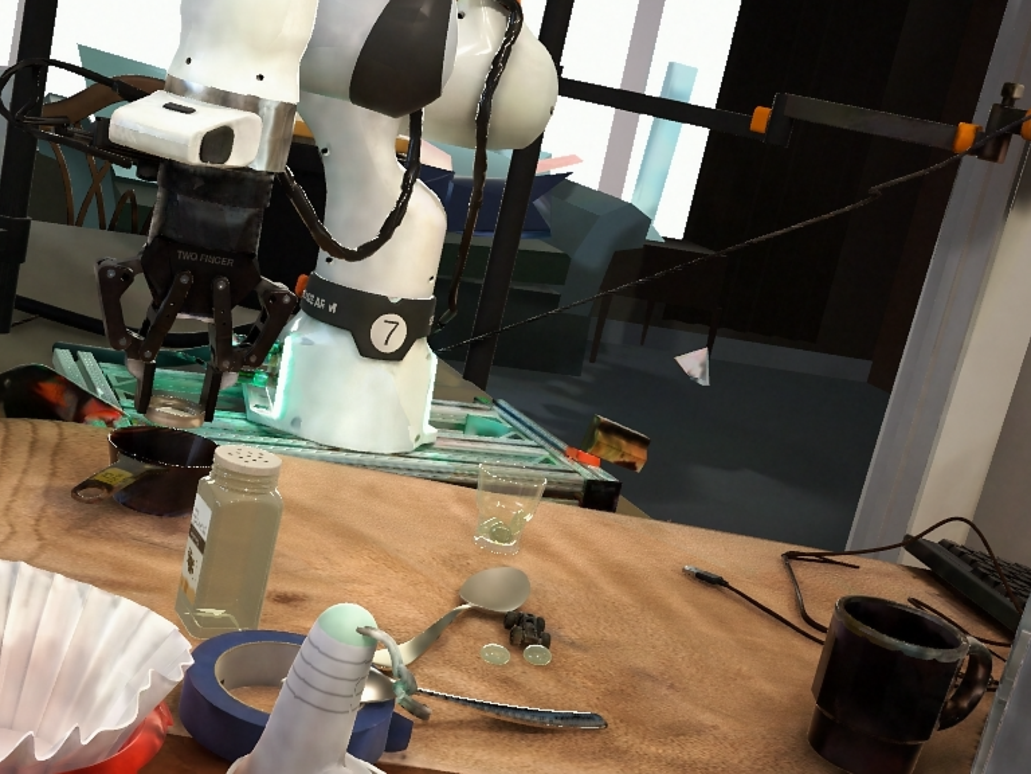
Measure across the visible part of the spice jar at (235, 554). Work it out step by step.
Physical span ≈ 5.1 cm
Opposite edges: (186, 545), (272, 562)
Span in the image = sqrt((272 - 186)^2 + (562 - 545)^2) = 88 px
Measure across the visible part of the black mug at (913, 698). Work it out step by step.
Physical span ≈ 9.6 cm
Opposite edges: (816, 671), (969, 714)
Span in the image = sqrt((969 - 816)^2 + (714 - 671)^2) = 159 px
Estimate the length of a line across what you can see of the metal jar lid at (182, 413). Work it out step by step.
Physical span ≈ 3.9 cm
Opposite edges: (147, 407), (203, 417)
Span in the image = sqrt((203 - 147)^2 + (417 - 407)^2) = 57 px
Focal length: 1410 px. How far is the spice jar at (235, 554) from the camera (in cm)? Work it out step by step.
Depth = focal length * physical span / span in the image = 1410 * 5.1 / 88 = 81.7 cm
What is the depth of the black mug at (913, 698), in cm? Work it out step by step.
Depth = focal length * physical span / span in the image = 1410 * 9.6 / 159 = 85.1 cm
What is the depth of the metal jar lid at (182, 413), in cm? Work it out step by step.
Depth = focal length * physical span / span in the image = 1410 * 3.9 / 57 = 96.5 cm
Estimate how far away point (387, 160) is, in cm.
121.8
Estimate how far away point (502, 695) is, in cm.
81.0
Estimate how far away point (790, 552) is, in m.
1.192
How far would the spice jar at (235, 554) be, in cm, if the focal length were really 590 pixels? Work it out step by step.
Depth = focal length * physical span / span in the image = 590 * 5.1 / 88 = 34.2 cm
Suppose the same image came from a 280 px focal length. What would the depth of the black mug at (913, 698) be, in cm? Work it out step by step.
Depth = focal length * physical span / span in the image = 280 * 9.6 / 159 = 16.9 cm
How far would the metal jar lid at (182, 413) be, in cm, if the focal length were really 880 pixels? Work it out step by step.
Depth = focal length * physical span / span in the image = 880 * 3.9 / 57 = 60.2 cm
